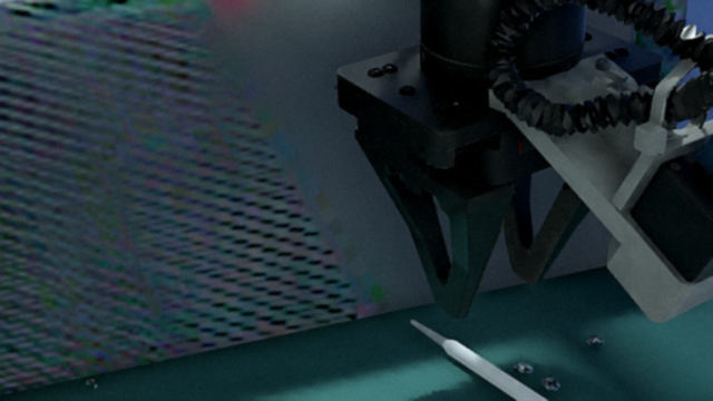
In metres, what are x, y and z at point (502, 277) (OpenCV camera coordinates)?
(0.069, 0.037, 0.502)

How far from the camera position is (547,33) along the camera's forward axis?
34.5cm

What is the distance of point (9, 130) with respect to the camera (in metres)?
0.39

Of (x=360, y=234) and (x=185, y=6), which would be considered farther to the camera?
(x=360, y=234)

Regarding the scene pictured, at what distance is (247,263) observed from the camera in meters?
0.45

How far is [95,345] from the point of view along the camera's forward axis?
0.44m

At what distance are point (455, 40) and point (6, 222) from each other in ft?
0.61

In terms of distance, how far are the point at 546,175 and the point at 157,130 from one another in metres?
0.18

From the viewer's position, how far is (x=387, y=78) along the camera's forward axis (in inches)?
14.58

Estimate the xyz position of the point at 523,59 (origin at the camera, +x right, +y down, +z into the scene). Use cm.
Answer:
(5.4, -4.6, 34.7)

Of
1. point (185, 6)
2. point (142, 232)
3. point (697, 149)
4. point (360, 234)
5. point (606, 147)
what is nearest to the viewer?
point (697, 149)

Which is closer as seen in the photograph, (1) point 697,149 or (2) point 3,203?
(1) point 697,149

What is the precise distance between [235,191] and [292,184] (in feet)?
0.08

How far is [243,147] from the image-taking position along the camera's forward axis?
1.409 feet

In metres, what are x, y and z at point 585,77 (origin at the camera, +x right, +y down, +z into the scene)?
(0.077, -0.041, 0.356)

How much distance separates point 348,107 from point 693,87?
128 millimetres

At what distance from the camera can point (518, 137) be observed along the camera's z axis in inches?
13.75

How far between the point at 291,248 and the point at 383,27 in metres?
0.10

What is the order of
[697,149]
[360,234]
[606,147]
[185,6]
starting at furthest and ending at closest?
[360,234] > [185,6] > [606,147] > [697,149]

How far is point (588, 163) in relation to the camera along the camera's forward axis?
330mm

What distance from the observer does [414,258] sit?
480 mm

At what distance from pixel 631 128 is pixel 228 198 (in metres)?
0.18

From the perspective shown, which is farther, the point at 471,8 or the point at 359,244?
the point at 359,244
